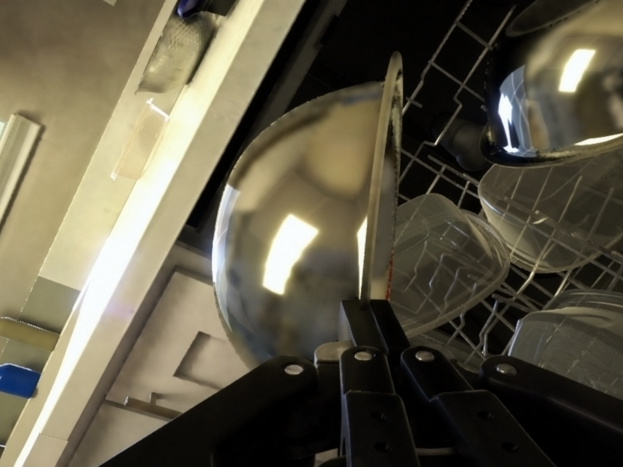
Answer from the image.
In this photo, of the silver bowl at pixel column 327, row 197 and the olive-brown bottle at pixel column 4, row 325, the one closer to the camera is the silver bowl.
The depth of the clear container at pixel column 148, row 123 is ninety-six centimetres.
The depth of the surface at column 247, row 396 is eleven centimetres.
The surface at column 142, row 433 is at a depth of sixty-nine centimetres.
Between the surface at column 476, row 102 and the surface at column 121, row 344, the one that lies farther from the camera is the surface at column 476, row 102.
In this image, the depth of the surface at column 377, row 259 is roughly thirty-four centimetres.
